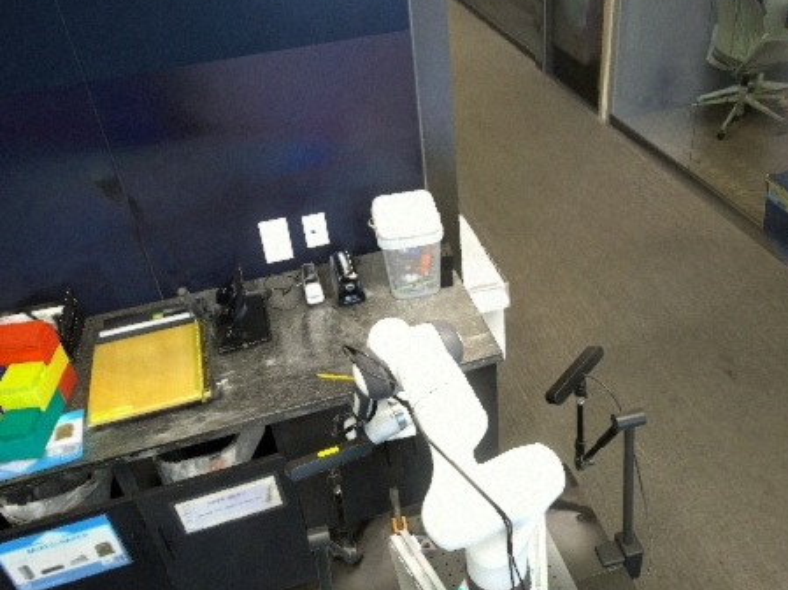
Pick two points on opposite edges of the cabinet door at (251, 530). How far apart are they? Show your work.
True size ≈ 40.6 cm
Endpoints: (161, 556), (303, 516)
Size in the image = √((303 - 161)² + (556 - 516)²) = 148 px
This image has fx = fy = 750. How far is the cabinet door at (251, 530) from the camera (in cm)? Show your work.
Distance from the camera = focal length · true size / size in the image = 750 · 40.6 / 148 = 205.7 cm
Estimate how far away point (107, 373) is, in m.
2.032
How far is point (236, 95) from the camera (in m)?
2.092
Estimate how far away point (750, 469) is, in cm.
277.0
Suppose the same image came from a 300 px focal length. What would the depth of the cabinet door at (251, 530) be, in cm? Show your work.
Distance from the camera = focal length · true size / size in the image = 300 · 40.6 / 148 = 82.3 cm
